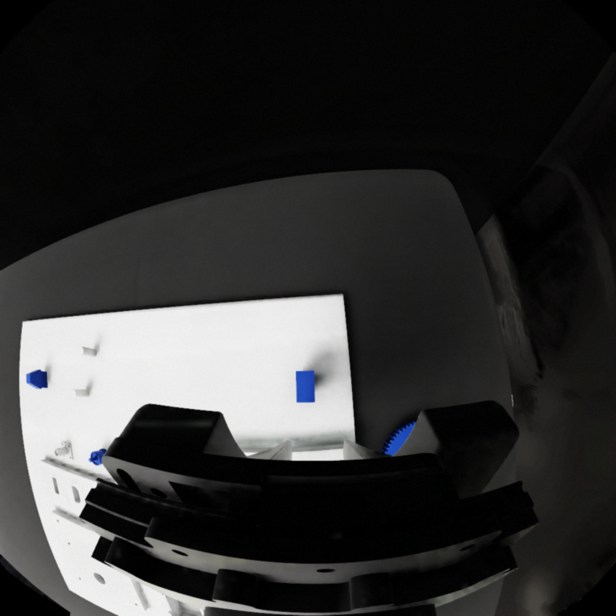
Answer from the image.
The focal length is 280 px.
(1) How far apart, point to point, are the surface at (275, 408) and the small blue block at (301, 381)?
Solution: 1.5 inches.
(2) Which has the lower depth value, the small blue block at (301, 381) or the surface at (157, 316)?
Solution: The small blue block at (301, 381).
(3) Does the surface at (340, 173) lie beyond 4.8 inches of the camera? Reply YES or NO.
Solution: YES.
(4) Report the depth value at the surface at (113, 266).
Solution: 9.0 inches.
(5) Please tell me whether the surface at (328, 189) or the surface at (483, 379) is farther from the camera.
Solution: The surface at (328, 189).
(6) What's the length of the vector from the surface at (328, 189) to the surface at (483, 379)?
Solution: 8.7 inches.
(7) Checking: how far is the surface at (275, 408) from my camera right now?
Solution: 7.5 inches.
